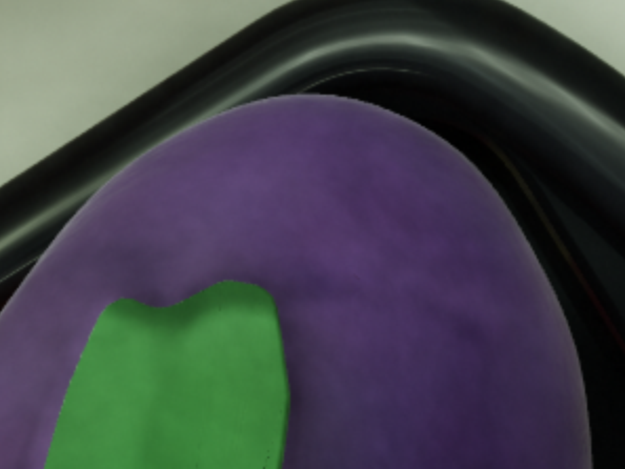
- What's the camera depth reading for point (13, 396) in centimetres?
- 8.3 cm
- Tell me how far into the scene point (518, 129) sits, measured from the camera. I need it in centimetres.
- 14.5 cm
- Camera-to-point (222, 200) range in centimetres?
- 9.2 cm
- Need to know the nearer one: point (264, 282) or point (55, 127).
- point (264, 282)
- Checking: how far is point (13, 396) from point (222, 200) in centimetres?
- 2.2 cm
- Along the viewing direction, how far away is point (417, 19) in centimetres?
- 14.8 cm
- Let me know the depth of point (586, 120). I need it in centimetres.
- 14.3 cm
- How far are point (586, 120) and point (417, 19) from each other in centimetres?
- 2.5 cm
